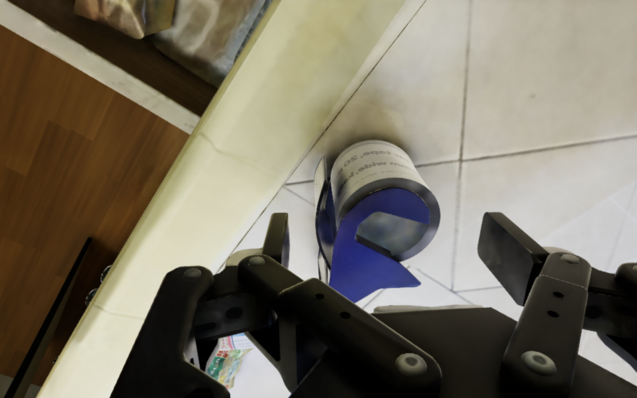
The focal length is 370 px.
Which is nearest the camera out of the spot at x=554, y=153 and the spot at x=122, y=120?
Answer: The spot at x=554, y=153
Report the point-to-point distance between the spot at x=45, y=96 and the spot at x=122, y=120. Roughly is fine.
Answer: 21cm
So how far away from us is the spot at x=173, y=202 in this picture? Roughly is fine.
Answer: 22cm
